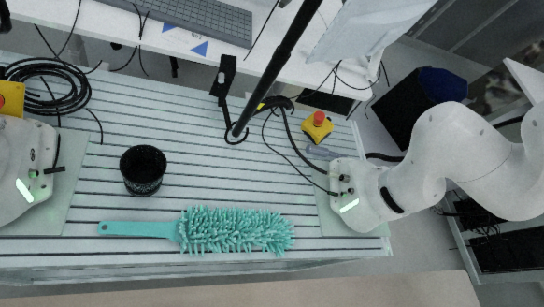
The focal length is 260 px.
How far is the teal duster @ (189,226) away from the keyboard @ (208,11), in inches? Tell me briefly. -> Best guess: 24.0 inches.
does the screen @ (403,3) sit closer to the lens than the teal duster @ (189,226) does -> No
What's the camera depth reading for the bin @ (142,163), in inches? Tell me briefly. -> Its depth is about 23.1 inches.
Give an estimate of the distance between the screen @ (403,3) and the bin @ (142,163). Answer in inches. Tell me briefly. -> roughly 32.0 inches
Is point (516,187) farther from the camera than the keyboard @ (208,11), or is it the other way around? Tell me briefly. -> It's the keyboard @ (208,11).
